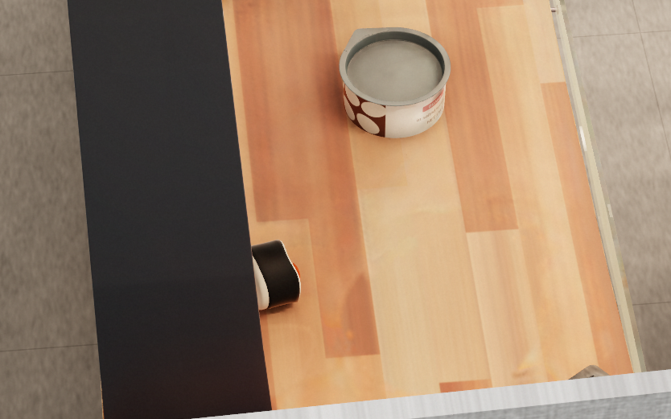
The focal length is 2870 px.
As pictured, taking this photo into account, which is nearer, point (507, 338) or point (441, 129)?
point (507, 338)

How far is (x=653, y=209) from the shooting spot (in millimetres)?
2355

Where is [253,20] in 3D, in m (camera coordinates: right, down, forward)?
(-0.050, -0.115, 1.750)

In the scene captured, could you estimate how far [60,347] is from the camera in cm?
225.4

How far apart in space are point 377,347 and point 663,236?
797 mm

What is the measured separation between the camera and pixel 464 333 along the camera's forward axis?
1586 mm

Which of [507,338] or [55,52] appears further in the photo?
[55,52]

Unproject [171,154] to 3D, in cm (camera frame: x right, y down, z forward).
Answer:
(-7.9, -2.6, 138.3)

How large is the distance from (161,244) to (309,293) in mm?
191

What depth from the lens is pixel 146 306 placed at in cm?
146.4

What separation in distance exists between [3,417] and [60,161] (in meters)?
0.271

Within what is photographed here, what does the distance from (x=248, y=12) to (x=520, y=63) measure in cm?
17.0

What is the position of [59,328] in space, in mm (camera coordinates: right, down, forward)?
(-218, 94, 2267)

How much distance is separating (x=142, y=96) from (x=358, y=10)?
1.392 ft

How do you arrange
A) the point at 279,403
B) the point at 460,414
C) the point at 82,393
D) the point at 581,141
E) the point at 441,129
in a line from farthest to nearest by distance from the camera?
the point at 581,141 → the point at 82,393 → the point at 441,129 → the point at 279,403 → the point at 460,414

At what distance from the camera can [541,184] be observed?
1.661 m

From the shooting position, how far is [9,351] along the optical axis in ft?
7.386

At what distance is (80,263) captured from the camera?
7.587 ft

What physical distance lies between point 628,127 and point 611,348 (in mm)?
856

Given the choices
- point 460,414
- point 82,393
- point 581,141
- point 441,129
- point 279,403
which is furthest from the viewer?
point 581,141

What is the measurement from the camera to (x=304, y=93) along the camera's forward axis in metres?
1.709

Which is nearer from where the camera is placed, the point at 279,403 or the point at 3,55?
the point at 279,403

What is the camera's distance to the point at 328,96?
67.22 inches
